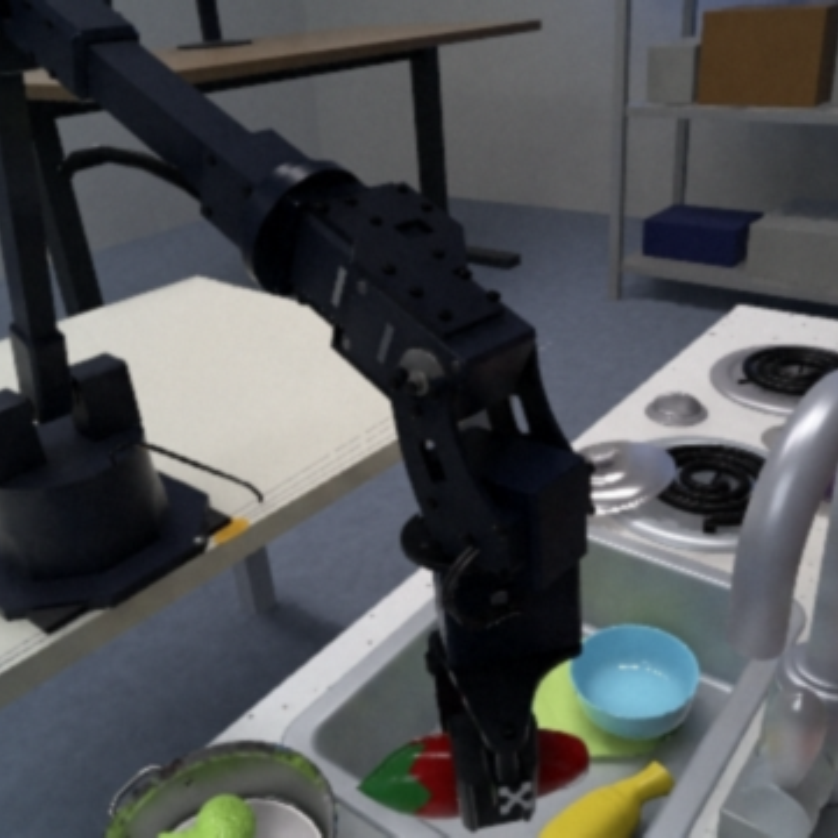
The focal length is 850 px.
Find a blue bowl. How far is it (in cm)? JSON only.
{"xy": [636, 662], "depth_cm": 54.5}
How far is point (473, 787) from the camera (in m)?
0.297
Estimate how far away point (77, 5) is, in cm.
33.0
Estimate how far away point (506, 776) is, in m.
0.260
